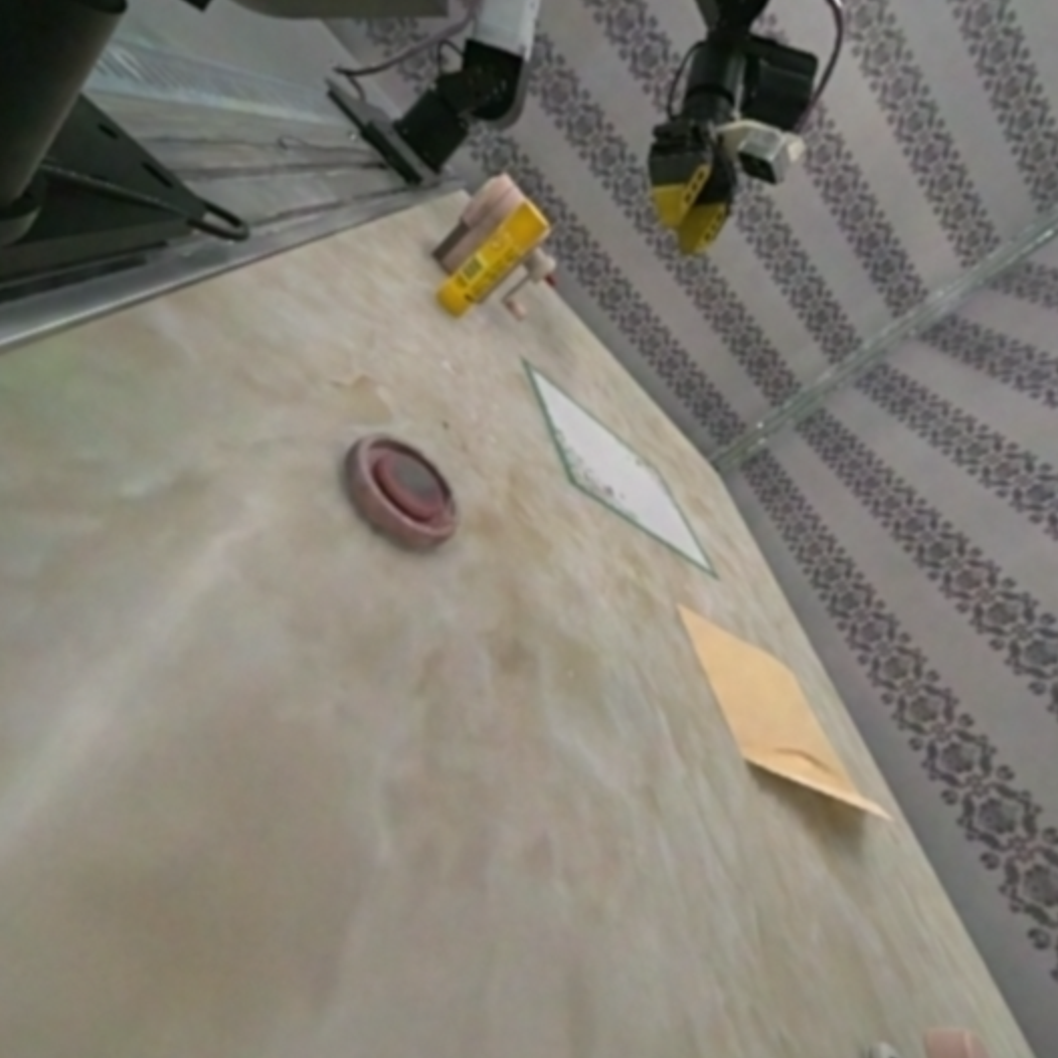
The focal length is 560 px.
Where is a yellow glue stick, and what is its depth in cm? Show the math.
Position in the image: (469, 278)
Opposite edges: (443, 307), (511, 239)
Size in pixels = sqrt((511 - 443)^2 + (307 - 239)^2) = 96 px
True size ≈ 7.0 cm
Distance from the camera = focal length * true size / size in pixels = 560 * 7.0 / 96 = 40.8 cm
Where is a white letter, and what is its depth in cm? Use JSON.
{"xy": [606, 479], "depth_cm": 46.8}
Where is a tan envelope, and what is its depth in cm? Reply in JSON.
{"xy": [757, 727], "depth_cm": 37.0}
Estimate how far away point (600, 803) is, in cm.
20.2
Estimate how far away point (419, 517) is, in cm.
21.5
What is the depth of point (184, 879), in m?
0.100
